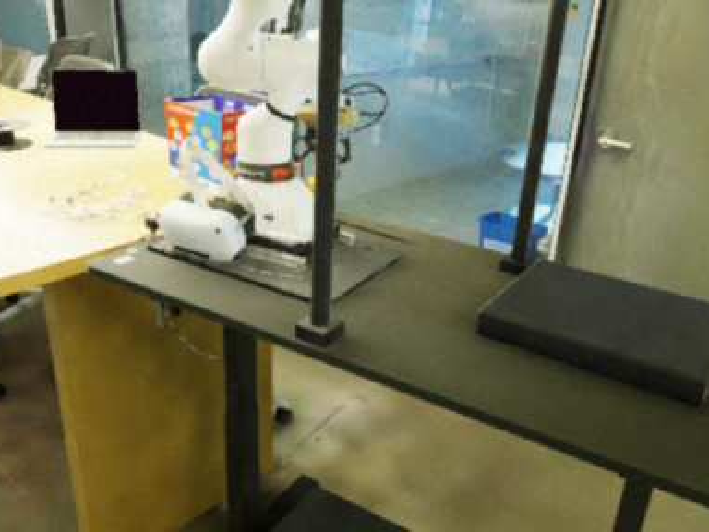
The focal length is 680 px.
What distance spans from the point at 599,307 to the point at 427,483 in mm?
1314

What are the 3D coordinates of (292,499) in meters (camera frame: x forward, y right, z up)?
(2.022, -0.186, -0.699)

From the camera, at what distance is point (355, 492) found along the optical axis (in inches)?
87.63

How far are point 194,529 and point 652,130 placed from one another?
235.8 centimetres

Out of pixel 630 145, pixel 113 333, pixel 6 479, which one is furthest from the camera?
pixel 630 145

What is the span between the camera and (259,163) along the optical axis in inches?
54.01

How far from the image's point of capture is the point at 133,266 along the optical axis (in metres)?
1.34

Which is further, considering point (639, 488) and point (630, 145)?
point (630, 145)

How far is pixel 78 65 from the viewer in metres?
2.99

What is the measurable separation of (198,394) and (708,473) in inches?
55.38

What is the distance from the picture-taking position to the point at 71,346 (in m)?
1.57

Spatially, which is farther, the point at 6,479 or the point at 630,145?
the point at 630,145

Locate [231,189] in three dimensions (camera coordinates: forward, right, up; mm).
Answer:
(1321, -241, 150)

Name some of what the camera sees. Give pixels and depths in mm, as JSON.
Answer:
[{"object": "laptop", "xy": [85, 98], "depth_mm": 2402}, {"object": "flat black box", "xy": [569, 307], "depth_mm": 1155}]

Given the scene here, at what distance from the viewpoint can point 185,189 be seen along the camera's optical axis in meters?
1.90

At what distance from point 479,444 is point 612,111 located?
155.1cm

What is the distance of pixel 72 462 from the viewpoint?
1.73 metres

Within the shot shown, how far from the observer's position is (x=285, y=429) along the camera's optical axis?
8.226ft
